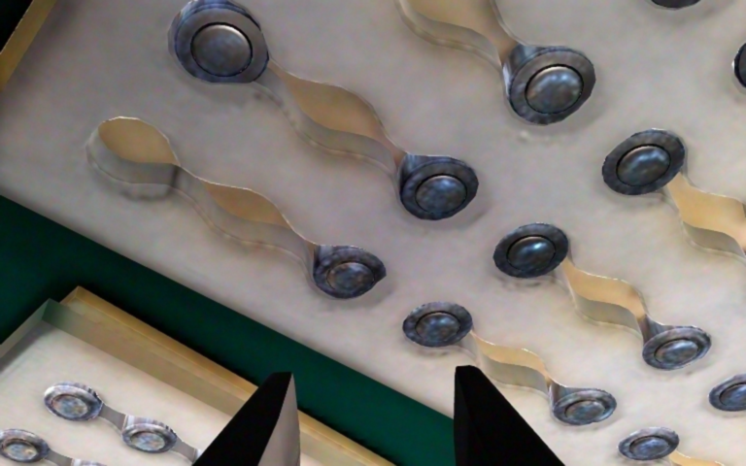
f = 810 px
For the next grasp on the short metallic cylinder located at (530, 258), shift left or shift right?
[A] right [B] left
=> [A]
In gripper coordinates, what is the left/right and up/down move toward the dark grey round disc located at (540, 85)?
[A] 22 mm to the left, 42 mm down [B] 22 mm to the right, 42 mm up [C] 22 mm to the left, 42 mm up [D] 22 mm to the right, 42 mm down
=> [B]
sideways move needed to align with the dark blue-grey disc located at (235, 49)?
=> 18 mm to the left.
